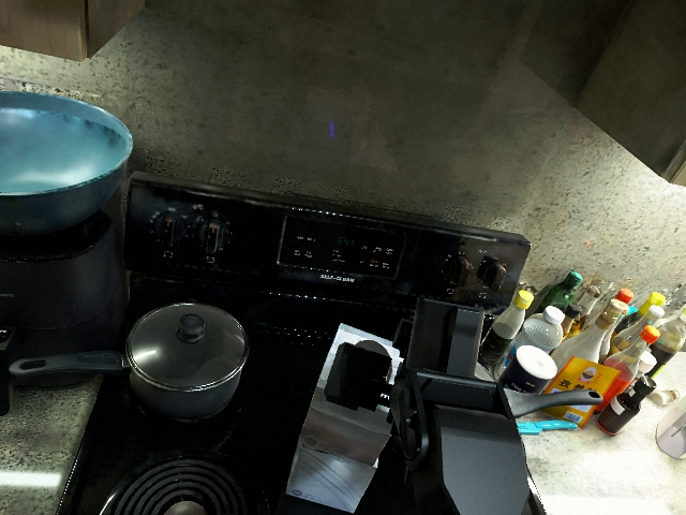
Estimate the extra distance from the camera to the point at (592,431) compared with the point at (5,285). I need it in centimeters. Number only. 37.7
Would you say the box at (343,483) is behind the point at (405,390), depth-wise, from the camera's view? yes
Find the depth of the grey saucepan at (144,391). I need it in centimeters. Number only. 78.3
